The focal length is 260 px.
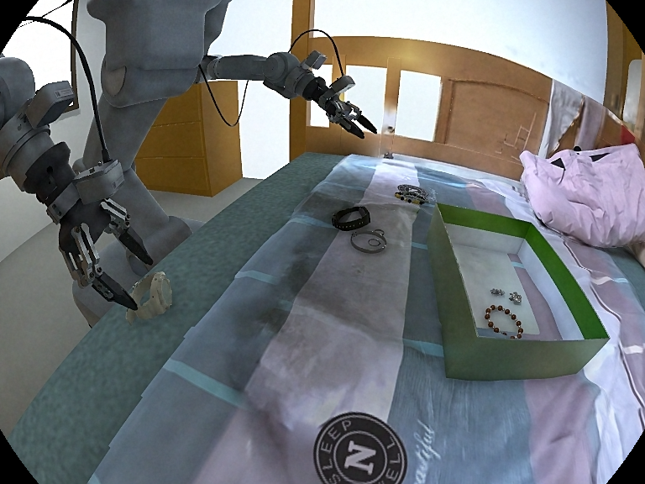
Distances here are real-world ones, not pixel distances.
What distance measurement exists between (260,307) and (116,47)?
0.547 m

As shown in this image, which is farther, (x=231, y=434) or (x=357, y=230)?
(x=357, y=230)

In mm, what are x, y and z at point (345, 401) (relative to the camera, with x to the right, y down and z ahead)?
(20, 141, 197)

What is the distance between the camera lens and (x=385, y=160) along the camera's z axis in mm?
873

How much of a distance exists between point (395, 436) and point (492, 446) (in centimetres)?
9.6

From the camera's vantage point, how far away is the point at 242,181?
2006 mm

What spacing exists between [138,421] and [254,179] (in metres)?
2.066

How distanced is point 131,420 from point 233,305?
181 mm

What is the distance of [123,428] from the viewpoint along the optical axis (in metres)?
0.146

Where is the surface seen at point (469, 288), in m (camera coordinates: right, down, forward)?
(0.210, 0.067, 0.323)

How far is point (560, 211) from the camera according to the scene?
467 millimetres

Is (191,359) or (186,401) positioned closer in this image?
(186,401)

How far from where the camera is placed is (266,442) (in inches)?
6.30

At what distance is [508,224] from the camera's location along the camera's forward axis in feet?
1.223

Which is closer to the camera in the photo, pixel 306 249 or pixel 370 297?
pixel 370 297

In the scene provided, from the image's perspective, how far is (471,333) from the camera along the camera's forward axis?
0.184 metres

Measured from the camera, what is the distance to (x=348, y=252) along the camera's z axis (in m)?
0.393
